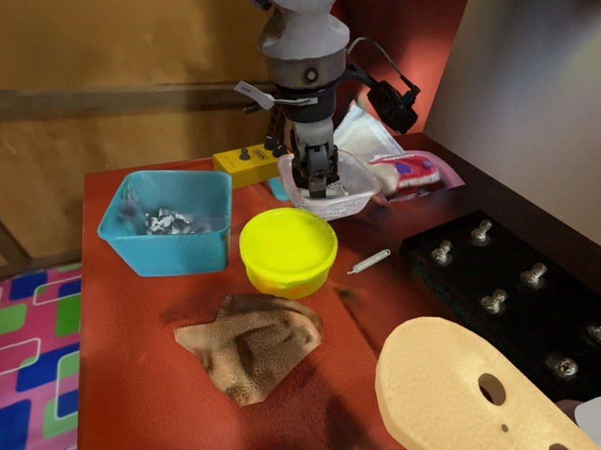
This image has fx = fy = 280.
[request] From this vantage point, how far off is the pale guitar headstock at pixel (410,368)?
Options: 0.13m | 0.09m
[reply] 0.09m
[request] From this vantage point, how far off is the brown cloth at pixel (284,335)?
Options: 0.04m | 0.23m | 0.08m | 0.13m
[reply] 0.23m
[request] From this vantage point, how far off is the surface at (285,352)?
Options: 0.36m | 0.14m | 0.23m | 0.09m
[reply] 0.23m
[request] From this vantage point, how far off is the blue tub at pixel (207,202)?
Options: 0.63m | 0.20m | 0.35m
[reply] 0.35m
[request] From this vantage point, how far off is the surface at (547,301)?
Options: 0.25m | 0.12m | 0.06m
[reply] 0.25m
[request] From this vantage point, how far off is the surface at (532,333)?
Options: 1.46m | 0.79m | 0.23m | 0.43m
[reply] 0.23m
